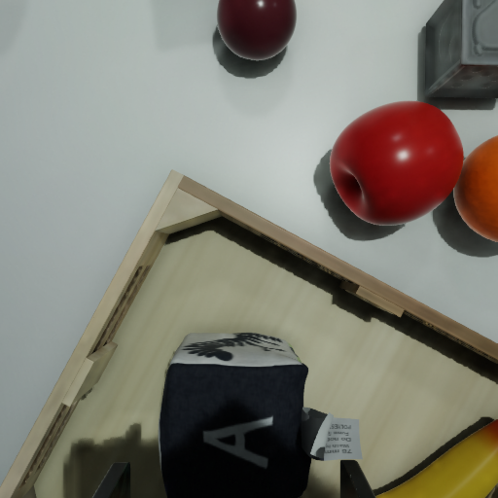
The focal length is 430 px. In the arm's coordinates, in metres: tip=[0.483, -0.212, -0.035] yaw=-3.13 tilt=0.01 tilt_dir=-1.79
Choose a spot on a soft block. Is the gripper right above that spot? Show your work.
Soft block: at (236, 423)
Going straight down, the gripper lands at: (239, 435)
Gap right in the picture ≈ -0.001 m
Gap up in the picture ≈ 0.006 m
Picture right, in the arm's axes = (cos(yaw), sin(yaw)) = (cos(-3.13), sin(-3.13)) = (-1.000, -0.012)
Picture up, in the arm's axes = (-sin(yaw), cos(yaw)) = (0.012, -1.000)
Move = gap right × picture right + gap up × picture up = -0.001 × (-1.000, -0.012) + 0.006 × (0.012, -1.000) = (0.001, -0.006) m
New position = tip + move = (0.483, -0.212) + (0.001, -0.006) = (0.484, -0.218) m
Distance to move = √(0.001² + (-0.006)²) = 0.006 m
Lined up (within 0.02 m)? 0.006 < 0.02, so yes
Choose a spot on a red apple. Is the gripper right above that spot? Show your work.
Red apple: at (382, 171)
Going straight down, the gripper lands at: (239, 435)
Gap right in the picture ≈ 0.080 m
Gap up in the picture ≈ 0.140 m
Picture right, in the arm's axes = (cos(yaw), sin(yaw)) = (cos(-3.13), sin(-3.13)) = (-1.000, -0.012)
Picture up, in the arm's axes = (-sin(yaw), cos(yaw)) = (0.012, -1.000)
Move = gap right × picture right + gap up × picture up = 0.080 × (-1.000, -0.012) + 0.140 × (0.012, -1.000) = (-0.078, -0.141) m
New position = tip + move = (0.483, -0.212) + (-0.078, -0.141) = (0.405, -0.353) m
Distance to move = √((-0.078)² + (-0.141)²) = 0.161 m
Lined up (within 0.02 m)? 0.161 ≥ 0.02, so no
